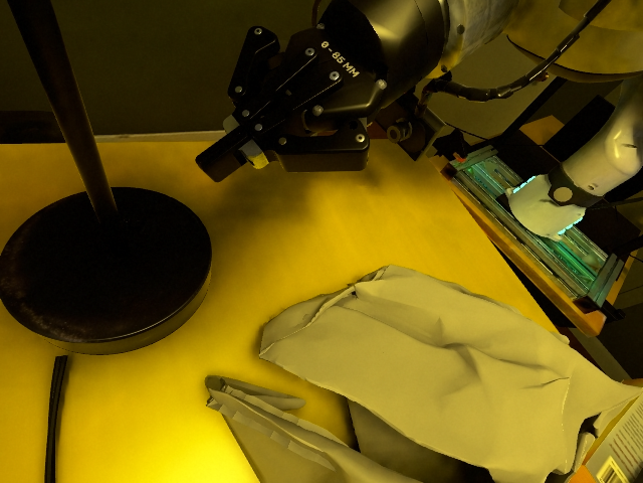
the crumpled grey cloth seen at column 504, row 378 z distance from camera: 0.161 m.
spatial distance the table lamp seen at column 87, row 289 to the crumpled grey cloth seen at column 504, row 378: 0.250 m.
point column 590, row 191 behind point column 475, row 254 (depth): 0.280 m.
